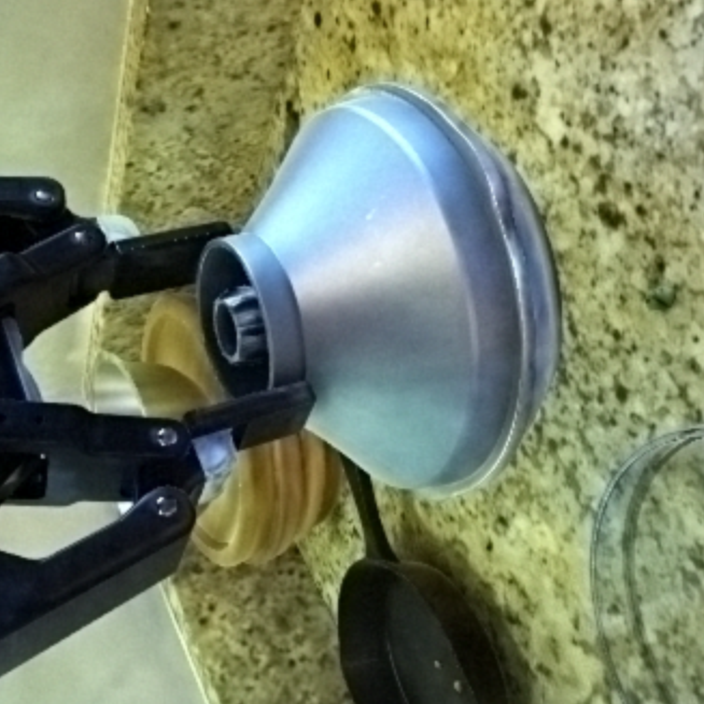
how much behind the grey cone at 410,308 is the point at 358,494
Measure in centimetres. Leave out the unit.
35.3
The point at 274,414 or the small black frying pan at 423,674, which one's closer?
point at 274,414
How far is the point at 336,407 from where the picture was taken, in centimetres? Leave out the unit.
30.2
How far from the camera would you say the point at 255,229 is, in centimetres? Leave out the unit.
30.7
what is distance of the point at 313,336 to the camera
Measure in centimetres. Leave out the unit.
29.1
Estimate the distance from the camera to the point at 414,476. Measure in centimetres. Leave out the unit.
31.8
